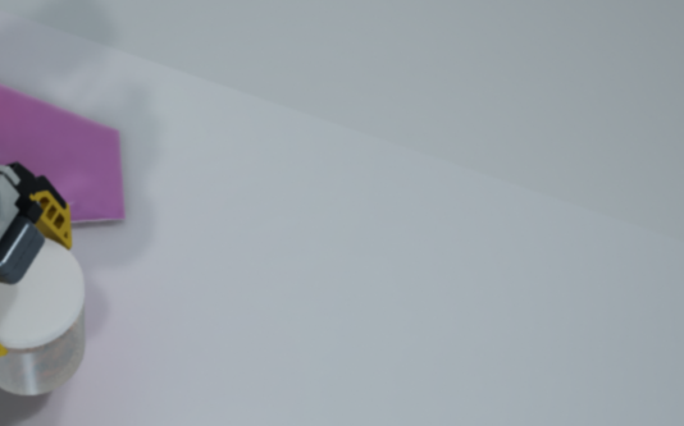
Compute the depth of the spot at pixel (74, 271) in camera coordinates. I need it in cm.
=> 75.1cm
What's nearer the camera in this picture, the spot at pixel (100, 177) or the spot at pixel (57, 271)?
=> The spot at pixel (57, 271)
The spot at pixel (27, 237) is how far from the camera in cm?
=> 64.6cm
What is the depth value of the spot at pixel (86, 131) in cm?
=> 104.1cm
What is the distance between the spot at pixel (27, 237) and the spot at pixel (82, 206), measured point to point in cm?
=> 35.3cm
The spot at pixel (78, 312) and the spot at pixel (82, 206): how much farther off is the second one in cm?
=> 24.5cm
How far does the spot at pixel (86, 131) sit from the spot at pixel (100, 177) in cm?
=> 5.8cm
Could you tell me how far apart the spot at pixel (74, 271) and the spot at pixel (78, 312) really are in cm?
=> 3.2cm
